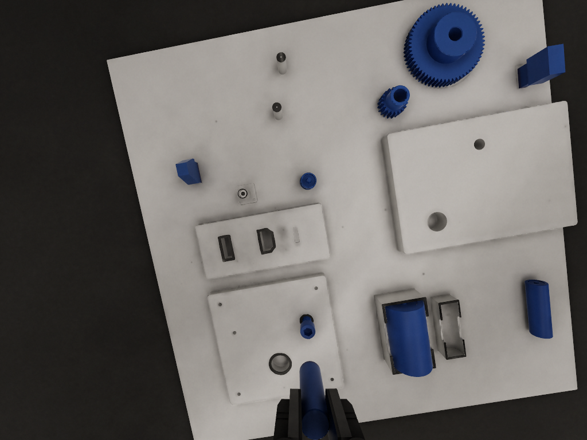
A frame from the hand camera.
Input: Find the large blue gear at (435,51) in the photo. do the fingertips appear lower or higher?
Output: lower
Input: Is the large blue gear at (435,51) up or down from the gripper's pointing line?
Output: up
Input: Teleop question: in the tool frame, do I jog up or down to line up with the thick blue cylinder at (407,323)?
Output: up
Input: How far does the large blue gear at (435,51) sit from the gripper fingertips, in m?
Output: roughly 0.275 m
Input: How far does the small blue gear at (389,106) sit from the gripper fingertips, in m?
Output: roughly 0.227 m
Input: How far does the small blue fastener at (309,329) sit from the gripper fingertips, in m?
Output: roughly 0.068 m
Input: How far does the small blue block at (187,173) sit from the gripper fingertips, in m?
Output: roughly 0.187 m
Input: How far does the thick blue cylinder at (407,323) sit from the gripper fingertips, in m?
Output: roughly 0.102 m
